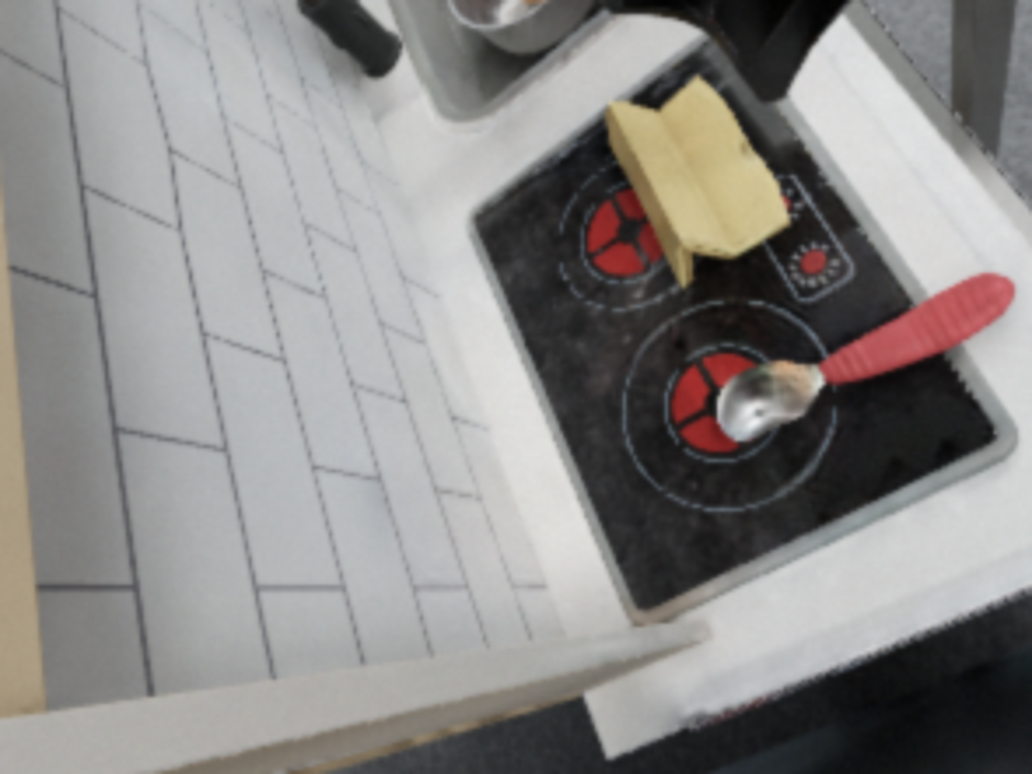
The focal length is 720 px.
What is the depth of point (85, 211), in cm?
24.5
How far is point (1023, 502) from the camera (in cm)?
29.8
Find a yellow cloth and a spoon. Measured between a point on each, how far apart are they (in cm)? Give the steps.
Yellow cloth: pixel (729, 201), depth ≈ 37.2 cm
Spoon: pixel (757, 408), depth ≈ 34.4 cm
Gap across the image ≈ 10.7 cm
Depth gap = 37.2 - 34.4 = 2.8 cm
Distance = sqrt(gap across the image^2 + depth gap^2) = sqrt(10.7^2 + 2.8^2) = 11.1 cm
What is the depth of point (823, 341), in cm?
34.3
